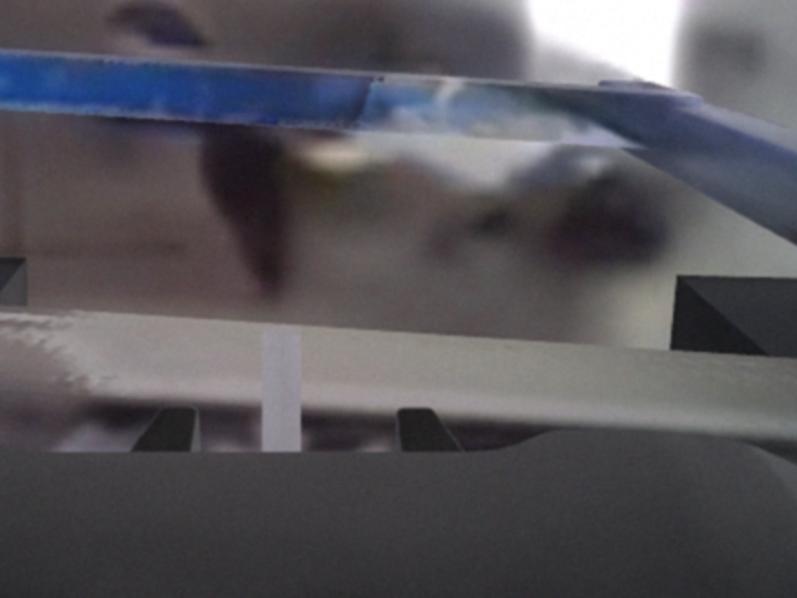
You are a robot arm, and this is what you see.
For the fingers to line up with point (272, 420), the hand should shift 3 millimeters to the left.
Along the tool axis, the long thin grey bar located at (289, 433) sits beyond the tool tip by 12 millimeters.
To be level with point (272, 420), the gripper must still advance 13 millimeters.
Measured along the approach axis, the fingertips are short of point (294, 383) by 15 millimeters.
